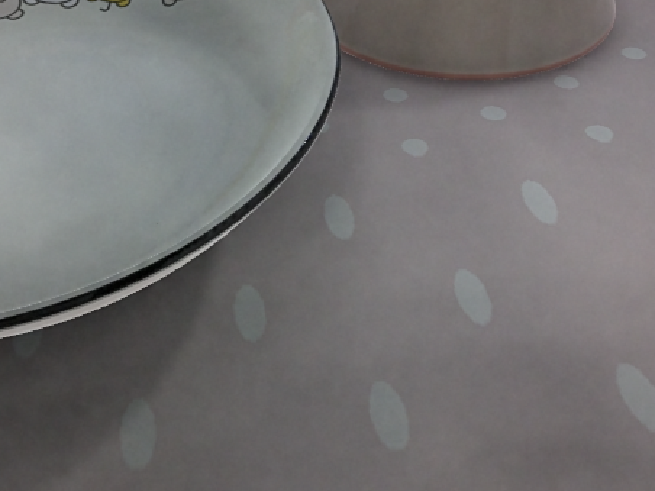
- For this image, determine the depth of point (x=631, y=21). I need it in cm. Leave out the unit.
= 35.0
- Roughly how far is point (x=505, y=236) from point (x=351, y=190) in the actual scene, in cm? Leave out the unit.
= 4.9
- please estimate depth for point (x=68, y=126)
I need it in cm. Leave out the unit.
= 25.7
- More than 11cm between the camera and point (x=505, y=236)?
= yes
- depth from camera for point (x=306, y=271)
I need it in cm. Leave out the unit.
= 24.1
